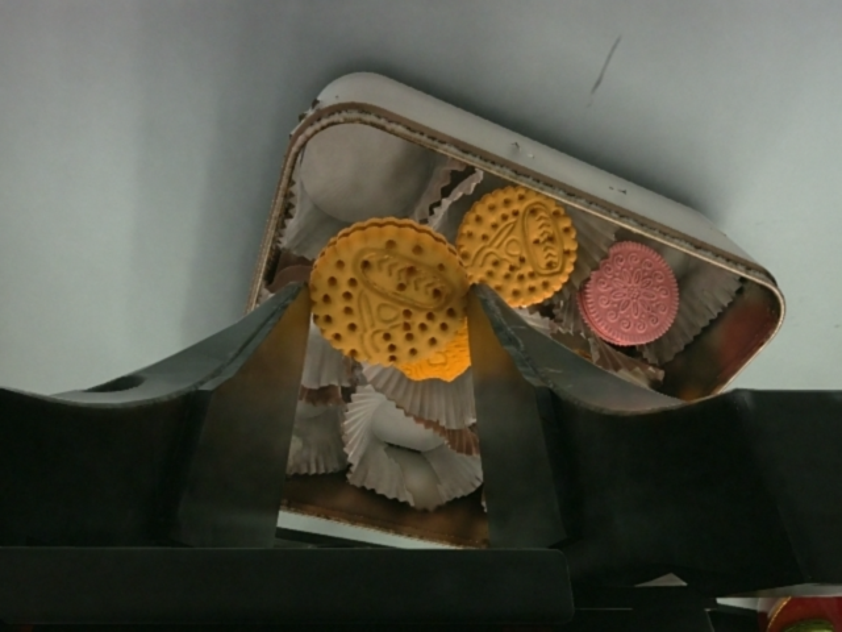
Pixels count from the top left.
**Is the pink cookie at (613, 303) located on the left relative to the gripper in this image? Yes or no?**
no

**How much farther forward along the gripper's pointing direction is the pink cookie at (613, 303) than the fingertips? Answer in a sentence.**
The fingertips would come level with the pink cookie at (613, 303) after a forward move of 1.3 in.

